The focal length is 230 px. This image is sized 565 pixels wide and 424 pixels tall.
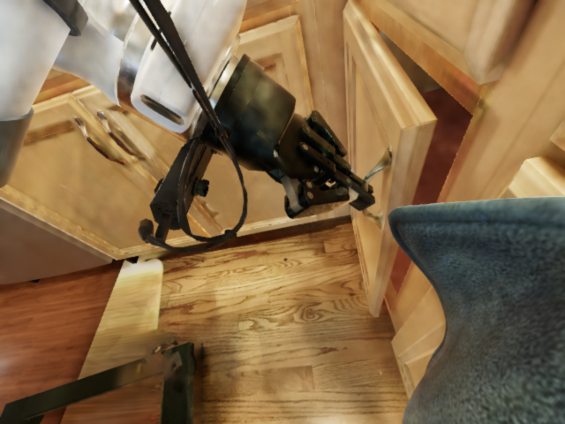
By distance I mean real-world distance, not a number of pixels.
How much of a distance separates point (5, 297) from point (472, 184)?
1.891m

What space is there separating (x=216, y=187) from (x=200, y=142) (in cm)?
48.8

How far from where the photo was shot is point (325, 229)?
0.930m

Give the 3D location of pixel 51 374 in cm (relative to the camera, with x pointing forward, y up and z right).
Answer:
(85.8, -60.6, -85.9)

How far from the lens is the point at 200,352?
2.527ft

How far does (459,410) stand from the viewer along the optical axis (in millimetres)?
104

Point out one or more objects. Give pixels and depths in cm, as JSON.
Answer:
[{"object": "cabinet door", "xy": [378, 109], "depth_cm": 22.4}]

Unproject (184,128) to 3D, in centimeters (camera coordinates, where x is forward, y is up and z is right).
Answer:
(14.5, 5.2, -6.1)

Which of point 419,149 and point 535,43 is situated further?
point 419,149

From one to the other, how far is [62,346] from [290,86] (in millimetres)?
1274

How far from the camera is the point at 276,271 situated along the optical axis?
874 millimetres

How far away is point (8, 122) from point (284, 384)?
0.789 meters

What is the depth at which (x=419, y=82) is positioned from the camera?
41.75 inches

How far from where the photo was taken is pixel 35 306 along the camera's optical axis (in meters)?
1.080

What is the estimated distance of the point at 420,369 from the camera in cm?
38.3

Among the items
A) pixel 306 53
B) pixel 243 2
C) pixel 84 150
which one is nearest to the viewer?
pixel 243 2

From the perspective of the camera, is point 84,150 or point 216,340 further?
point 216,340

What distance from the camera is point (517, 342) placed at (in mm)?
89
